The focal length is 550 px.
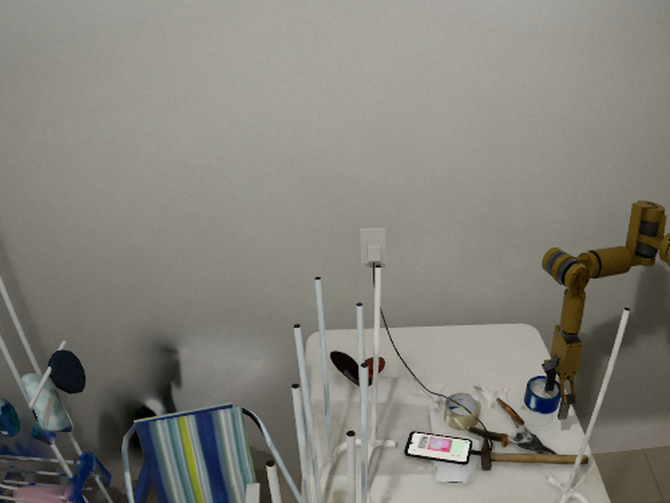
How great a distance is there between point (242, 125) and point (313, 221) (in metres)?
0.355

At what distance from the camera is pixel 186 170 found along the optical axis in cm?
154.7

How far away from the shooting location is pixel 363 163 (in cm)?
154.0

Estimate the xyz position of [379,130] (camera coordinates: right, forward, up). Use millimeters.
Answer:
(124, 1495, 338)

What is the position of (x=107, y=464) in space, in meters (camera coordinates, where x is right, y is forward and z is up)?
(-1.025, 2.165, -0.941)

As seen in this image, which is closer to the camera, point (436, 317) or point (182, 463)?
point (182, 463)

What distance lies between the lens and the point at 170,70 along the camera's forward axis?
55.45 inches

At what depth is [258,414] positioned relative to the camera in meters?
1.992

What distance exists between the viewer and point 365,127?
1.491 metres

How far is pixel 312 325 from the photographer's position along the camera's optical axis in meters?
1.799

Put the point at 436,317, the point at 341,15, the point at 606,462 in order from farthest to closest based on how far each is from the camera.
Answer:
the point at 606,462, the point at 436,317, the point at 341,15

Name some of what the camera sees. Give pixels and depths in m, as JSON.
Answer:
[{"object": "folding beach chair", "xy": [186, 466], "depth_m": 1.421}]

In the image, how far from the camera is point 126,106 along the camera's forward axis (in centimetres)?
145.1

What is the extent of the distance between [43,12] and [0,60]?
20.7 centimetres

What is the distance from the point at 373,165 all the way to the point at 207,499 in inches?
42.46

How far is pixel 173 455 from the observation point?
141.3 cm

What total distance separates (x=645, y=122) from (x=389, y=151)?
0.791 meters

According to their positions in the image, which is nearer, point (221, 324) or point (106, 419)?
point (221, 324)
